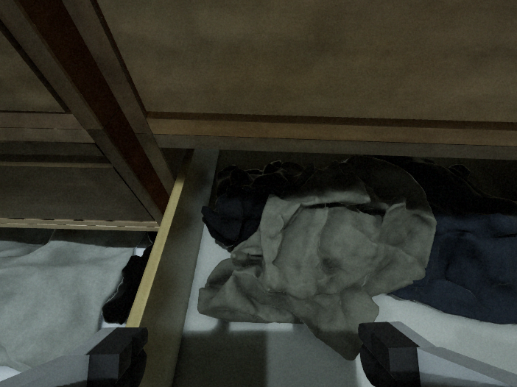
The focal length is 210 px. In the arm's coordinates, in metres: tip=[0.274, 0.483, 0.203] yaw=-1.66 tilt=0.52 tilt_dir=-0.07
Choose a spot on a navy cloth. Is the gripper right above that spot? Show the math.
Navy cloth: at (242, 214)
Where the gripper would land: (252, 343)
Gap right in the image ≈ -0.011 m
Gap up in the image ≈ 0.138 m
Image right, in the arm's axes = (cos(yaw), sin(yaw)) = (cos(-1.66), sin(-1.66)) = (-0.089, -0.996)
Image up, in the arm's axes = (-sin(yaw), cos(yaw)) = (0.996, -0.089)
Move = gap right · image right + gap up · image up = -0.011 · (-0.089, -0.996) + 0.138 · (0.996, -0.089) = (0.138, -0.001) m
Goal = tip + move = (0.274, 0.483) + (0.138, -0.001) = (0.412, 0.482) m
Distance to move = √(0.138² + (-0.001)²) = 0.138 m
Lined up (within 0.02 m)? 0.138 ≥ 0.02, so no
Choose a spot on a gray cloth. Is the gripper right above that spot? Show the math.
Gray cloth: at (340, 215)
Where the gripper would land: (252, 343)
Gap right in the image ≈ 0.121 m
Gap up in the image ≈ 0.134 m
Image right, in the arm's axes = (cos(yaw), sin(yaw)) = (cos(-1.66), sin(-1.66)) = (-0.089, -0.996)
Image up, in the arm's axes = (-sin(yaw), cos(yaw)) = (0.996, -0.089)
Move = gap right · image right + gap up · image up = 0.121 · (-0.089, -0.996) + 0.134 · (0.996, -0.089) = (0.123, -0.132) m
Goal = tip + move = (0.274, 0.483) + (0.123, -0.132) = (0.397, 0.351) m
Distance to move = √(0.123² + (-0.132)²) = 0.180 m
Lined up (within 0.02 m)? 0.180 ≥ 0.02, so no
